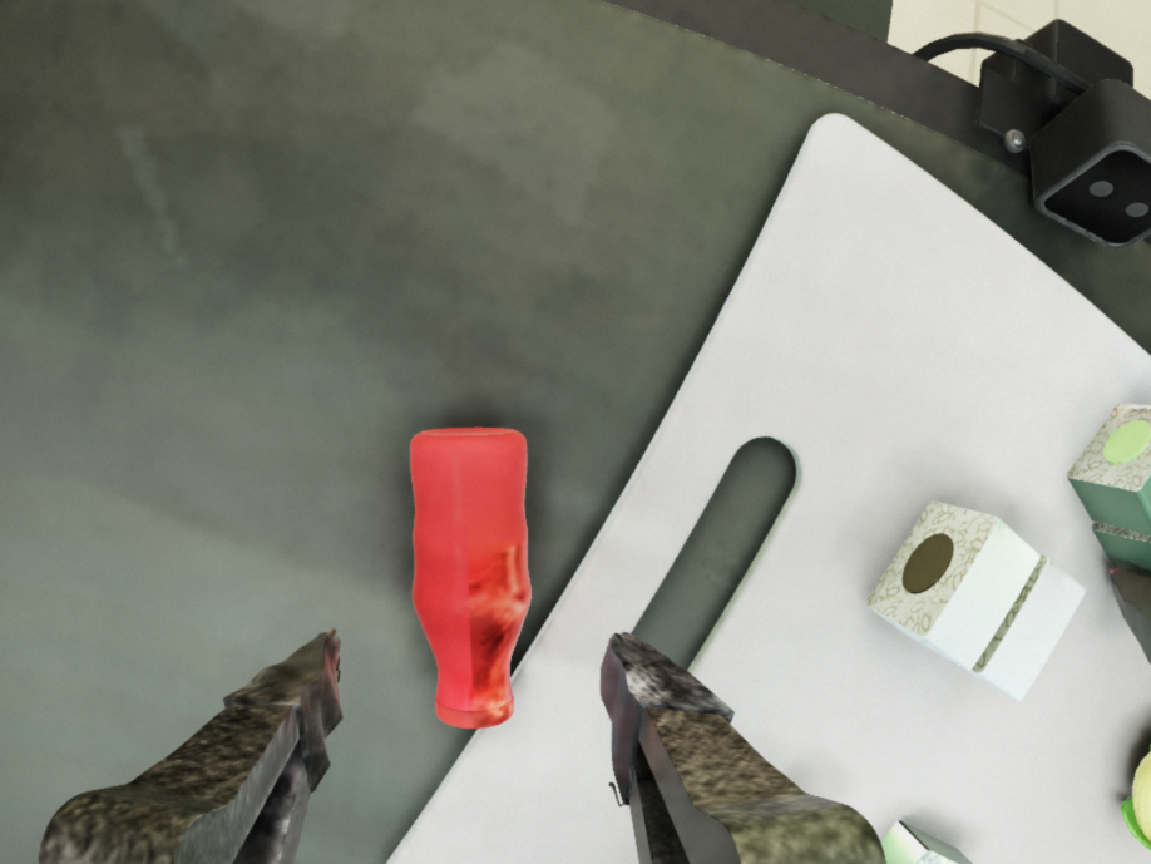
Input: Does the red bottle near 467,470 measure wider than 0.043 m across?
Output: No.
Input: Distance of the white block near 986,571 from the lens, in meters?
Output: 0.167 m.
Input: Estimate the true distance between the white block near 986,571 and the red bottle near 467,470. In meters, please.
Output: 0.136 m.
